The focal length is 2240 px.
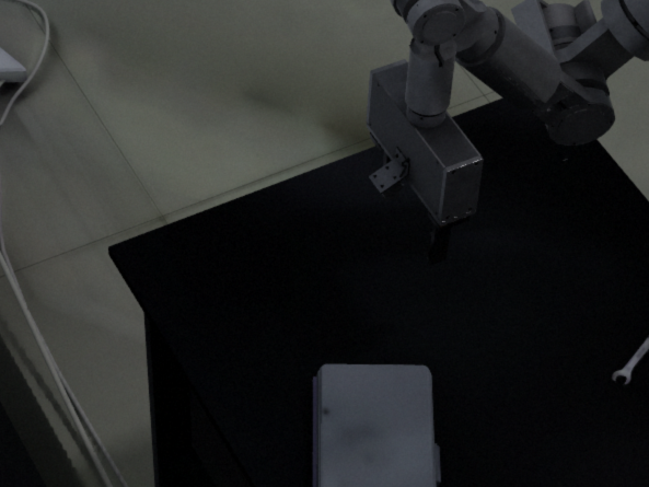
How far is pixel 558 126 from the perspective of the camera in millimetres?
2480

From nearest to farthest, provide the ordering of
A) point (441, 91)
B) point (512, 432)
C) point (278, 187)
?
1. point (441, 91)
2. point (512, 432)
3. point (278, 187)

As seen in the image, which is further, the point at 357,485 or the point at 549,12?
the point at 549,12

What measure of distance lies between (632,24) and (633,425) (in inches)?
17.15

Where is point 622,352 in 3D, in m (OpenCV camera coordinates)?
(0.334, 0.123, 2.515)

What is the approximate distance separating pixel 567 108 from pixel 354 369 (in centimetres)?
36.9

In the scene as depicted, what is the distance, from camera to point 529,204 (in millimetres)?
2660

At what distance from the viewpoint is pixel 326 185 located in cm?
267.3

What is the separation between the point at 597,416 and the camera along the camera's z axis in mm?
2457

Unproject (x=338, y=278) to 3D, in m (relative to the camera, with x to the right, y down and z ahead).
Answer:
(0.016, 0.040, 2.578)

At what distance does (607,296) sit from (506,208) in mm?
172

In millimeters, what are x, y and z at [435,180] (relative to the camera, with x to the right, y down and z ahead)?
(114, -66, 2315)

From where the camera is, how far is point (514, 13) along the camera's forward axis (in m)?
2.529

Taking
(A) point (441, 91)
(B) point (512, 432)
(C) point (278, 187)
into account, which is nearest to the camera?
(A) point (441, 91)

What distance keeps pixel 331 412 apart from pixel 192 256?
0.298 meters

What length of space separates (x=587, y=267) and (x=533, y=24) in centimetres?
29.6

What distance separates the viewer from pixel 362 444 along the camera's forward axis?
2379mm

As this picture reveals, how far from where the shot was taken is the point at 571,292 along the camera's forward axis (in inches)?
101.24

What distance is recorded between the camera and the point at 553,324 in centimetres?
254.0

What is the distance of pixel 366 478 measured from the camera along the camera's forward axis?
7.712 ft

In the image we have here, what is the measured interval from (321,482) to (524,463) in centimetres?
22.9

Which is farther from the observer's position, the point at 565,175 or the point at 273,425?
the point at 565,175
